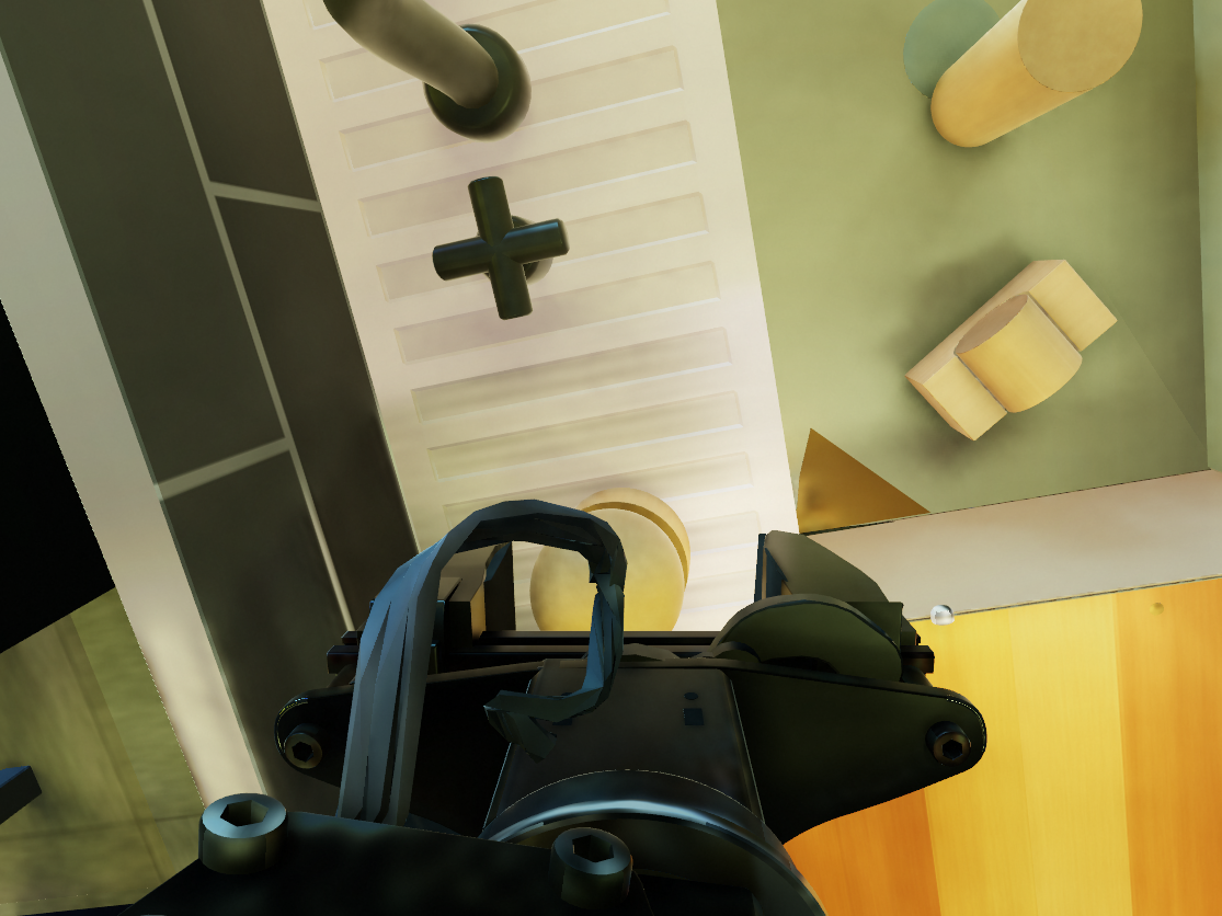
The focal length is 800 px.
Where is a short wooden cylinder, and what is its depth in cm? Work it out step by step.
Location: (1016, 332)
Edges: (985, 316), (1053, 394)
Apparent size = sqrt((1053 - 985)^2 + (394 - 316)^2) = 103 px
Physical size ≈ 3.7 cm
Depth = focal length * physical size / apparent size = 800 * 3.7 / 103 = 28.7 cm
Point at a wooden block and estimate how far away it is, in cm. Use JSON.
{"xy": [1059, 282], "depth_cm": 26.9}
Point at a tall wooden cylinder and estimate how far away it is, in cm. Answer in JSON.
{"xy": [1012, 68], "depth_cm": 20.8}
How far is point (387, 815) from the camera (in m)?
0.063
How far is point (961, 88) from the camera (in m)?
0.248
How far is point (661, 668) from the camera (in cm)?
11.2
